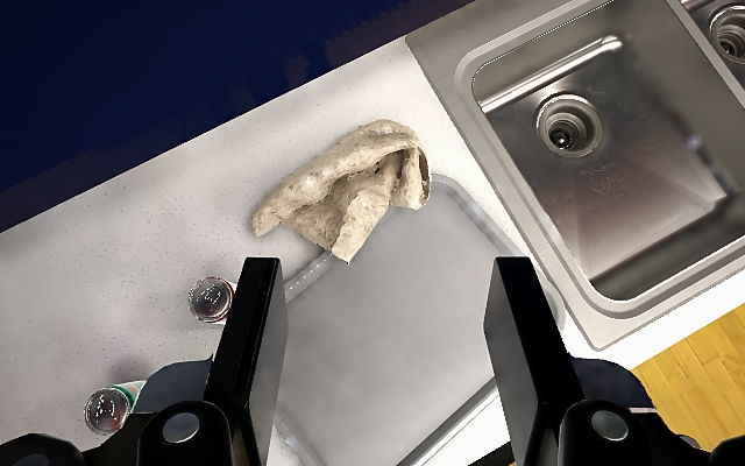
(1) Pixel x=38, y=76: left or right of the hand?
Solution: Left
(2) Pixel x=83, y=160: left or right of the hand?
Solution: Left
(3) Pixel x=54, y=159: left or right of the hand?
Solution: Left
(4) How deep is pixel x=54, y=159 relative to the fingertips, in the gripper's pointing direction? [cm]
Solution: 2 cm
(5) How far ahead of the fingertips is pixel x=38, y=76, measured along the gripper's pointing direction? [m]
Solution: 0.04 m
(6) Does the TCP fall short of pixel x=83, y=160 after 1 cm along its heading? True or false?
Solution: True
